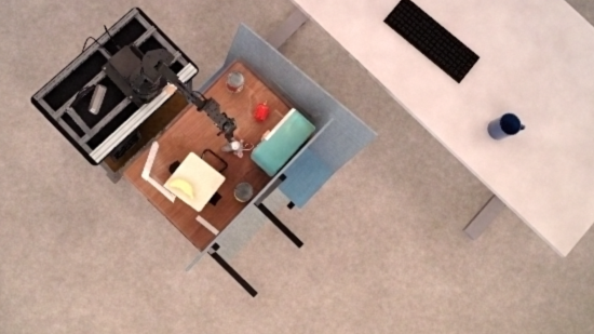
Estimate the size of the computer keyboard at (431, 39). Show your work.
Actual span ~ 35.7 cm
Endpoints: (394, 8), (469, 70)
Apparent span = sqrt((469 - 394)**2 + (70 - 8)**2) = 97 px
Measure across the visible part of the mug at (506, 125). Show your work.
Actual span ~ 11.3 cm
Endpoints: (489, 134), (519, 119)
Apparent span = sqrt((519 - 489)**2 + (134 - 119)**2) = 34 px
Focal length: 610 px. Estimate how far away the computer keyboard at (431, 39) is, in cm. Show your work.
Depth = focal length * actual span / apparent span = 610 * 35.7 / 97 = 224.5 cm
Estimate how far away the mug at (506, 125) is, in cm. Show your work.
Depth = focal length * actual span / apparent span = 610 * 11.3 / 34 = 202.7 cm
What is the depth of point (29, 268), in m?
2.72
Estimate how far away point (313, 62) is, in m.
2.97
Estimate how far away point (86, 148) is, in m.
2.18
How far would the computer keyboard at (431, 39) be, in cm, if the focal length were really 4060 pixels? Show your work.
Depth = focal length * actual span / apparent span = 4060 * 35.7 / 97 = 1494.2 cm
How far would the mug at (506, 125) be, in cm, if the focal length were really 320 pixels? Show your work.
Depth = focal length * actual span / apparent span = 320 * 11.3 / 34 = 106.4 cm
